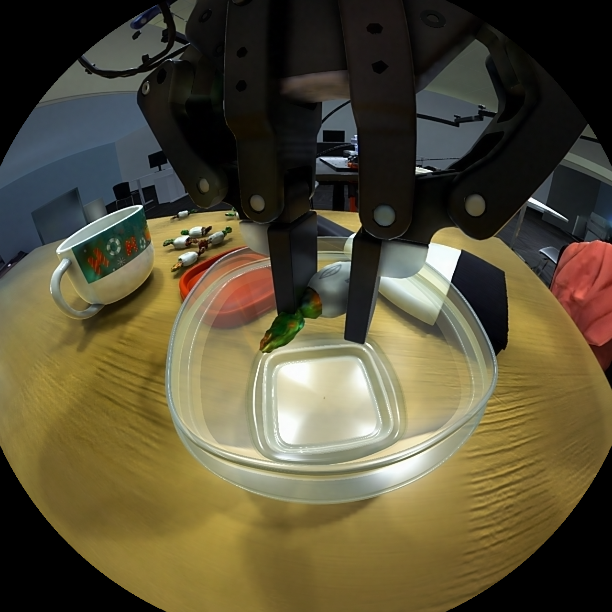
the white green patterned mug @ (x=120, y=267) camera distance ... 179 millimetres
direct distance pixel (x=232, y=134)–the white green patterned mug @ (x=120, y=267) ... 199 millimetres
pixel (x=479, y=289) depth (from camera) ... 169 millimetres
